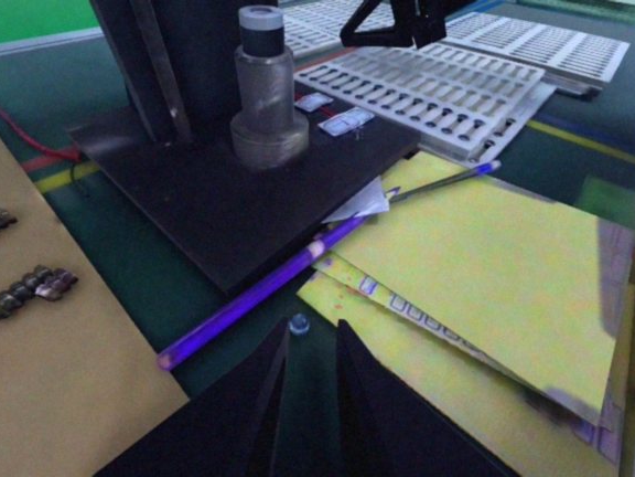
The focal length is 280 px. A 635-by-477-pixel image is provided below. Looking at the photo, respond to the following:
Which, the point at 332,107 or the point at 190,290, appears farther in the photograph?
the point at 332,107

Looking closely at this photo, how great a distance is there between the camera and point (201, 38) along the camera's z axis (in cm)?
19.8

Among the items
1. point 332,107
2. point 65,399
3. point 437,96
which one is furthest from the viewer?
point 437,96

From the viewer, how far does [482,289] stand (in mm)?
152

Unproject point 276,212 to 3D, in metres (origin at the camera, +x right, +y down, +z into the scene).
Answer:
(-0.027, -0.016, 0.175)

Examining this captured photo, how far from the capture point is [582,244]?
0.17m

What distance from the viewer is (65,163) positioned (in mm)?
218

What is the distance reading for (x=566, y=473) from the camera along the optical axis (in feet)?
0.37

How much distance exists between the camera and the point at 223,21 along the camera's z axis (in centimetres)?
20.3

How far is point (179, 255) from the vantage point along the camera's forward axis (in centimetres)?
17.0

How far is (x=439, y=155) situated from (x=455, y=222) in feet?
0.28

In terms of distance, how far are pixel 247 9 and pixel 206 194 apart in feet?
0.36

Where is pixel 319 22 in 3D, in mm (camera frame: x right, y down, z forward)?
(1, -373, 481)

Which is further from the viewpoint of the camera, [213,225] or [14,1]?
[14,1]

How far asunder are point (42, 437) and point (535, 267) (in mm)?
248

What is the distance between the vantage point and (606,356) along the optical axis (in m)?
0.13

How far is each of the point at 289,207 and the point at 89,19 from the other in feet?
1.88
